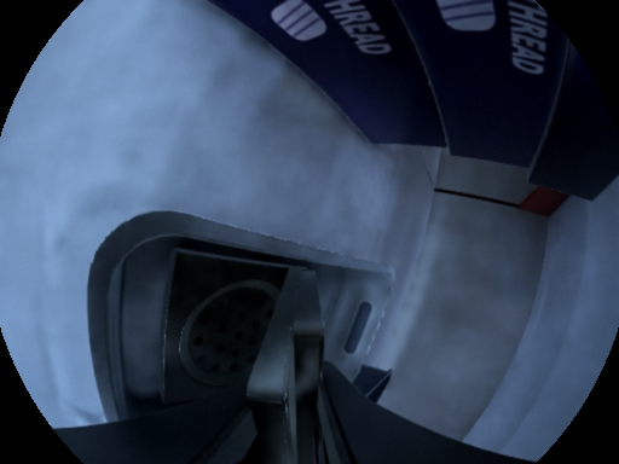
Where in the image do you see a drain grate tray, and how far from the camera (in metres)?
(143, 236), 0.040 metres

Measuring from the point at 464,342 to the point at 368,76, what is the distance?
499 millimetres

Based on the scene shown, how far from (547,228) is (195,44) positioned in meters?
0.605

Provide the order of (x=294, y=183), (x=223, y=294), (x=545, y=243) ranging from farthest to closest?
(x=545, y=243)
(x=294, y=183)
(x=223, y=294)

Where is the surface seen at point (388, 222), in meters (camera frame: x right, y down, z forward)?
(0.101, -0.012, 0.273)

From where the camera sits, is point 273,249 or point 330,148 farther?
point 330,148

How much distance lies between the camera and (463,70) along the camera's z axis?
7.0cm

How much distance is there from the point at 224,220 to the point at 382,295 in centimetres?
14.2

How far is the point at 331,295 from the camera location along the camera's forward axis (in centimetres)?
20.0

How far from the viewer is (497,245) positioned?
354 millimetres

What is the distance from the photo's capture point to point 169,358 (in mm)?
85

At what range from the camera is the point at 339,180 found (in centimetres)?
17.5

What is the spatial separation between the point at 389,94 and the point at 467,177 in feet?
1.463

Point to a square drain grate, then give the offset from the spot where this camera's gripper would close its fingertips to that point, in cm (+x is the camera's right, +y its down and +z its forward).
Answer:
[266,396], offset (-0.3, -2.2, -3.6)

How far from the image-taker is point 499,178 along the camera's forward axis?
37.0 cm

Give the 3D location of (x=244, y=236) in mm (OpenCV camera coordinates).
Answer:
(-18, 1, 61)

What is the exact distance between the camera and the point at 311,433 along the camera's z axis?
1.87 inches

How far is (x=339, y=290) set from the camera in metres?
0.201

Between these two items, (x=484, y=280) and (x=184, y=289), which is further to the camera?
(x=484, y=280)
